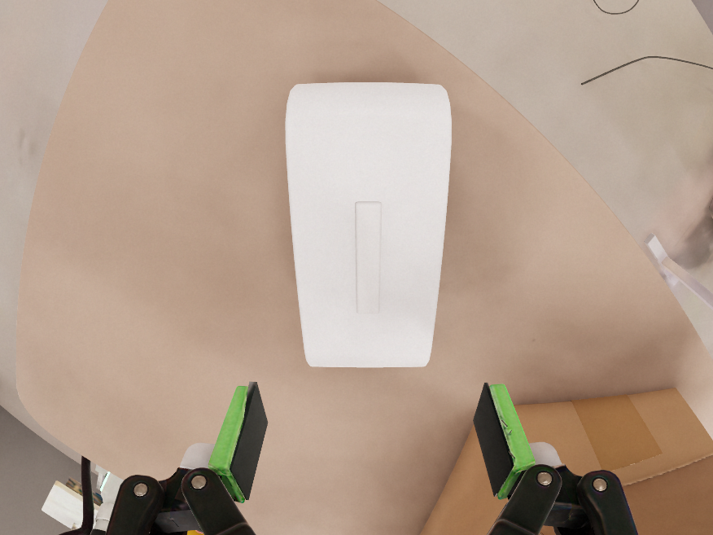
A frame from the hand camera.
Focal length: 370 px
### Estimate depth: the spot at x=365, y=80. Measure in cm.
18cm

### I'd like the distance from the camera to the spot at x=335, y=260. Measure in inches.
6in

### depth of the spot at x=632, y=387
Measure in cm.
28cm

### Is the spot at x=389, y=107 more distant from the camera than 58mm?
yes

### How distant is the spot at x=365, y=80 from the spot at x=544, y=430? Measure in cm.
29cm

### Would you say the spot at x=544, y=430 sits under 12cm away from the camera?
no

